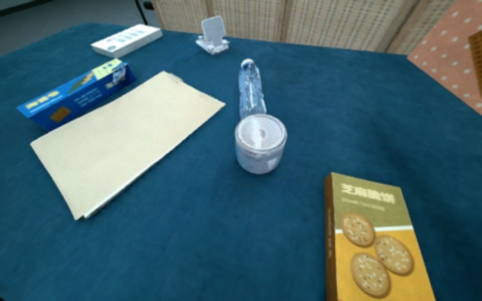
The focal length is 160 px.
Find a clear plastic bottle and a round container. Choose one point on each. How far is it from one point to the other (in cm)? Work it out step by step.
Clear plastic bottle: at (252, 88), depth: about 29.3 cm
Round container: at (273, 134), depth: about 21.1 cm
Offset across the image: about 9.7 cm
Depth offset = 29.3 - 21.1 = 8.2 cm
Straight-line distance = sqrt(offset across the image^2 + depth offset^2) = sqrt(9.7^2 + 8.2^2) = 12.7 cm
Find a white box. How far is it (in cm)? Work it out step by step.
Pixel: (109, 47)
Edges: (99, 53), (159, 28)
Size in pixels = sqrt((159 - 99)^2 + (53 - 28)^2) = 65 px
Physical size: about 21.0 cm
Depth = focal length * physical size / size in pixels = 160 * 21.0 / 65 = 51.7 cm
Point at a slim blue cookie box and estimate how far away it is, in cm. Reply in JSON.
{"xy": [51, 107], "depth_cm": 29.8}
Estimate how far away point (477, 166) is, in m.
0.244
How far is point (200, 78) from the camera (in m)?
0.403
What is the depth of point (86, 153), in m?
0.274
